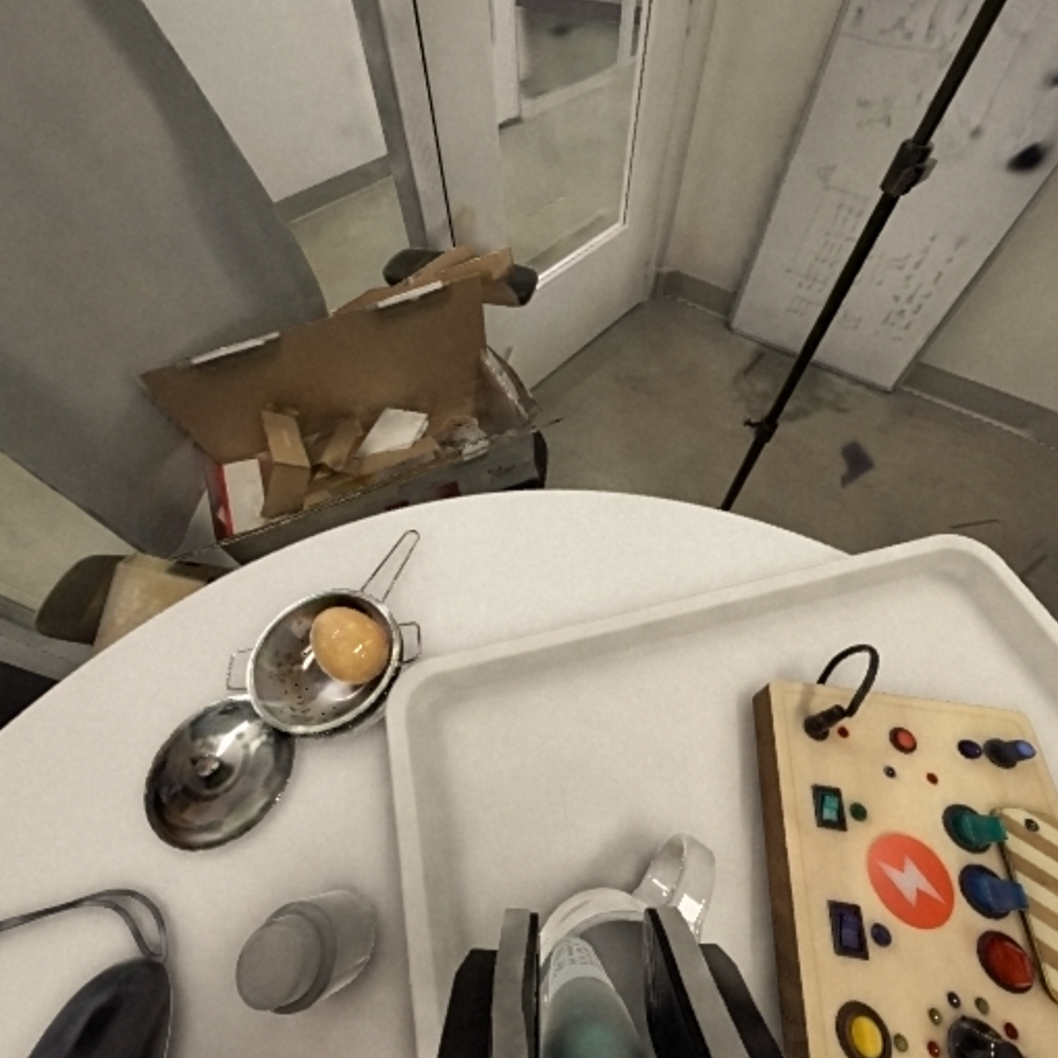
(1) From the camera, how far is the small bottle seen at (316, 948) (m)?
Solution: 0.212 m from the camera.
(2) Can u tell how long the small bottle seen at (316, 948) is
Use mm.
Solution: My estimate is 73 mm.
